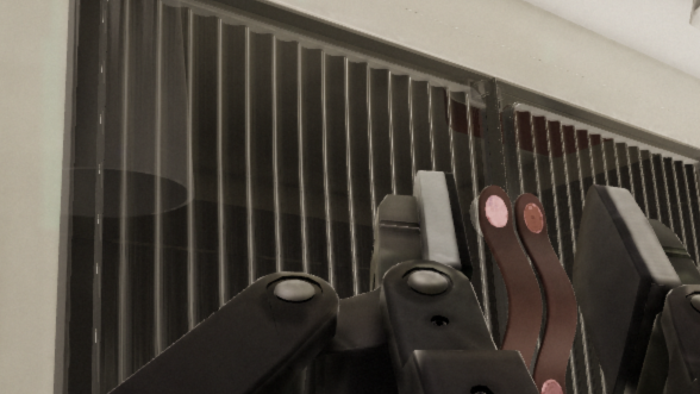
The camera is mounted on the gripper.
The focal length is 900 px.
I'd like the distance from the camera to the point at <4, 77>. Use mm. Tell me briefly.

Close to 247 mm.

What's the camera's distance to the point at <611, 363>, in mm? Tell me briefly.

About 142 mm from the camera.

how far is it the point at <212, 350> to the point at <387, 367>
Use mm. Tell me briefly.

It comes to 26 mm.

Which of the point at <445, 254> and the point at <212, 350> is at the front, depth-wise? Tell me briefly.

The point at <212, 350> sits closer.

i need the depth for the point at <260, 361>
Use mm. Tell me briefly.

103 mm from the camera.

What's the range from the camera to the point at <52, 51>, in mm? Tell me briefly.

Approximately 259 mm.

